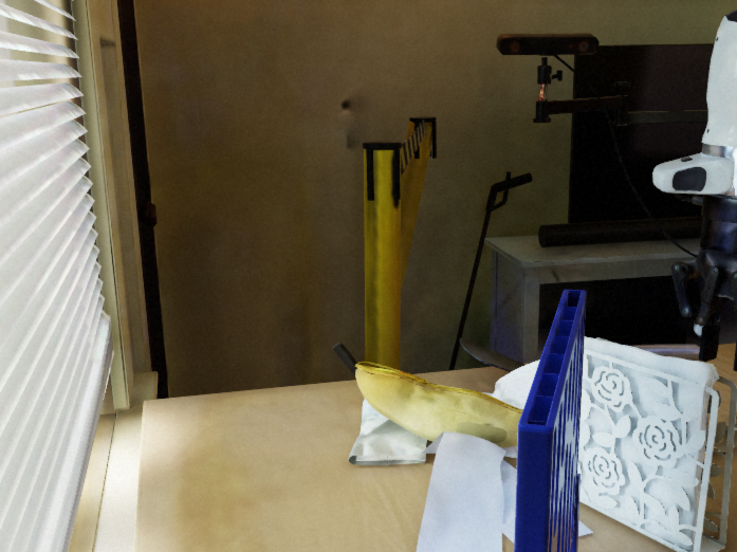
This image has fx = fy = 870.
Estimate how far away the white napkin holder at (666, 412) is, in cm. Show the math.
Real size ≈ 13.6 cm
Edges: (581, 450), (731, 462)
Size in the image = √((731 − 581)² + (462 − 450)²) = 150 px
Distance from the camera = focal length × real size / size in the image = 870 × 13.6 / 150 = 78.9 cm
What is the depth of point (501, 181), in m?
2.802
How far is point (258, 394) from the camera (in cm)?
113.0
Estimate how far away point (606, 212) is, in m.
2.644
